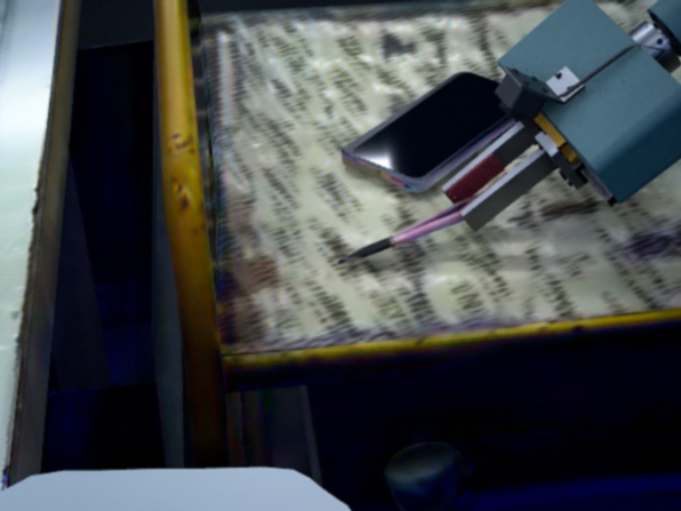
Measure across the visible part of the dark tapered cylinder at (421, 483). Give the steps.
Real span ≈ 5.0 cm
Edge pixels: (394, 497), (460, 466)
Span in pixels = sqrt((460 - 394)^2 + (497 - 466)^2) = 73 px
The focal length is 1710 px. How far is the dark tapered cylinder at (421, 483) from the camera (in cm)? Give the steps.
Distance = focal length * real span / span in pixels = 1710 * 5.0 / 73 = 117.1 cm
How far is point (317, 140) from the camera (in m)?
1.226
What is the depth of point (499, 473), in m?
1.222
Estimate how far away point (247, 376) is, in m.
1.046
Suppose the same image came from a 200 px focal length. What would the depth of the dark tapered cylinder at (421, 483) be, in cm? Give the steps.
Distance = focal length * real span / span in pixels = 200 * 5.0 / 73 = 13.7 cm
